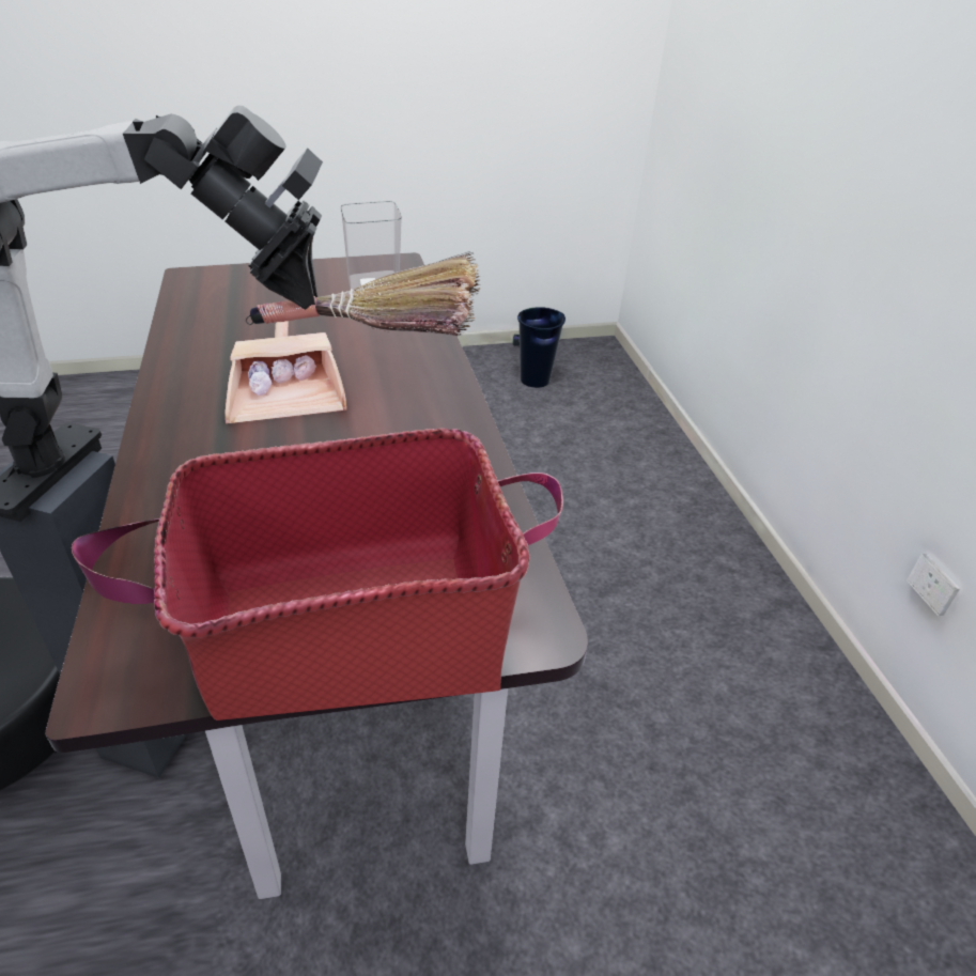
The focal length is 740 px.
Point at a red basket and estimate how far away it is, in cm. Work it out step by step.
Location: (392, 608)
Endpoints: (105, 597), (529, 553)
Apparent size = sqrt((529 - 105)**2 + (597 - 553)**2) = 426 px
Physical size ~ 43.1 cm
Distance = focal length * physical size / apparent size = 740 * 43.1 / 426 = 74.9 cm
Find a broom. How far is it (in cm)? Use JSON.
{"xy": [435, 291], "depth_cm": 94.4}
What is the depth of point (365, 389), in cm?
132.1
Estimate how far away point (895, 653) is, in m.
1.577
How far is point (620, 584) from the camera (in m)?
1.900
